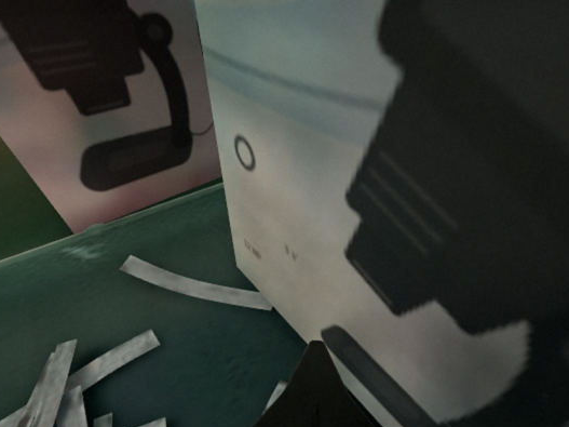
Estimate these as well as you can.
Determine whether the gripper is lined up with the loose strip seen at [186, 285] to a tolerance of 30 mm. Nope
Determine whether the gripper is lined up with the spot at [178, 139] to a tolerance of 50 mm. Nope
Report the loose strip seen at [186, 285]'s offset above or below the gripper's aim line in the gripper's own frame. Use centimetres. down by 1.3
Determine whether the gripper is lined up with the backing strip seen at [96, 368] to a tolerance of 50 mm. Nope
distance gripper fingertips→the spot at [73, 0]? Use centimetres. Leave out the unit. 18.4
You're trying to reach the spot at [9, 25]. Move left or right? left
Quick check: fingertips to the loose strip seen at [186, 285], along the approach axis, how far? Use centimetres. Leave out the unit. 6.1
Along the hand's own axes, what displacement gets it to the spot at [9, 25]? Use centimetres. left by 13.1, up by 10.9, forward by 7.0
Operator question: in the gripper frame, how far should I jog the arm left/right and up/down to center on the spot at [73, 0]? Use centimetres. left by 11.1, up by 12.1
